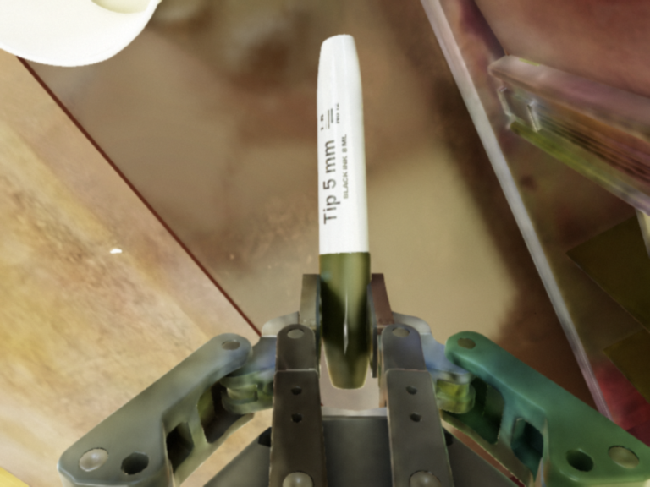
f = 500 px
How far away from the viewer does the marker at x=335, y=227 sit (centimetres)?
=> roughly 18.6 centimeters
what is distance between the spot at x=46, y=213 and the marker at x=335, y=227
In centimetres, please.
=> roughly 25.6 centimeters
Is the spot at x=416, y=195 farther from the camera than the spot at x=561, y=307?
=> no
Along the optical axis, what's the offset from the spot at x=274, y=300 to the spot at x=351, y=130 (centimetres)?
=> roughly -20.3 centimeters
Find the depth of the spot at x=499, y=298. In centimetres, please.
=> roughly 41.3 centimeters
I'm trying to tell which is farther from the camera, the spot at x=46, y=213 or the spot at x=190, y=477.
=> the spot at x=190, y=477
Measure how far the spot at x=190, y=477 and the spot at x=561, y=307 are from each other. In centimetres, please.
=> roughly 39.6 centimeters
